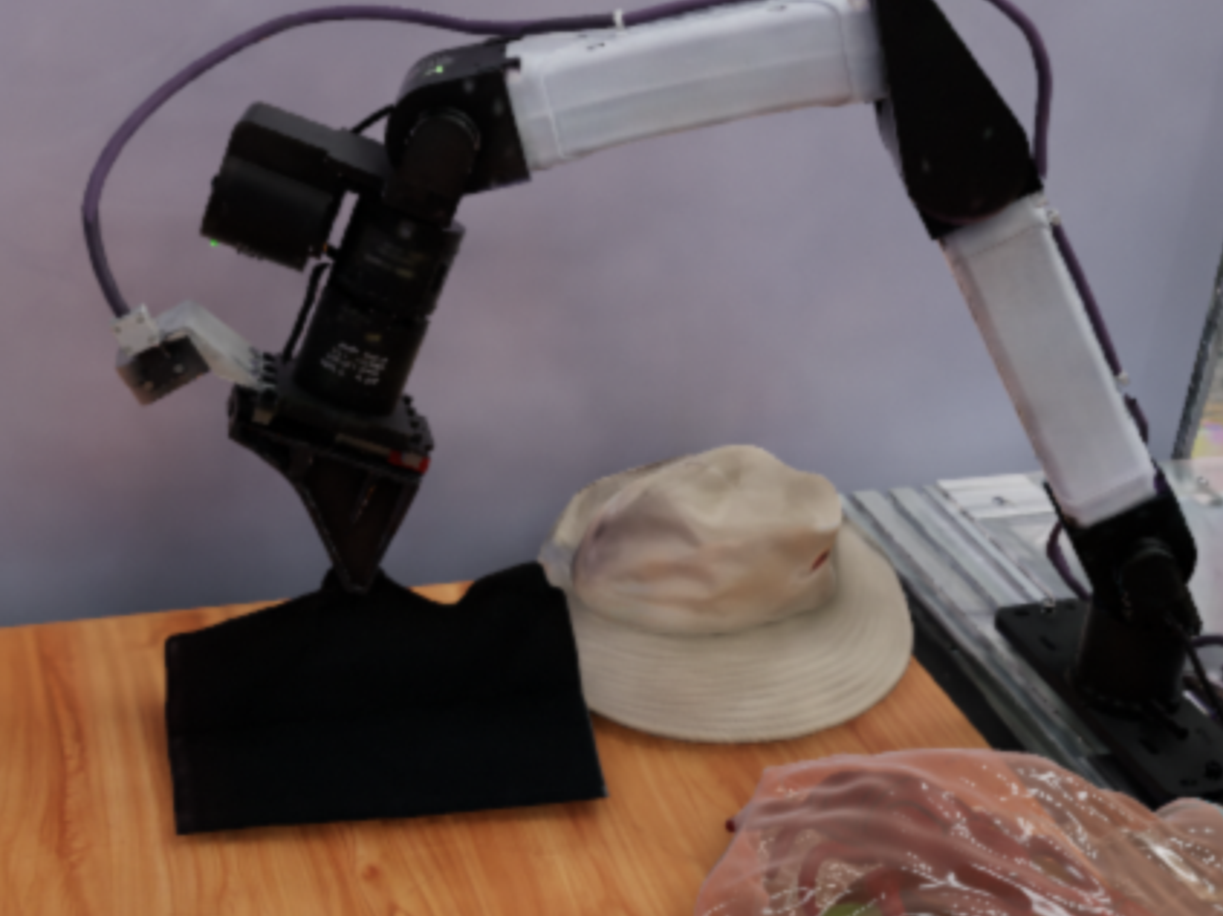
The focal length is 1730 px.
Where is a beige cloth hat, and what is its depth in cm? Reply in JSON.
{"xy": [741, 582], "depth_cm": 101.7}
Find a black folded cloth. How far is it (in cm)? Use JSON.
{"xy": [458, 720], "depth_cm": 94.4}
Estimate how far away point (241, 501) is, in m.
1.113
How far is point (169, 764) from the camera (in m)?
0.917
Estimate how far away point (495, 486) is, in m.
1.180
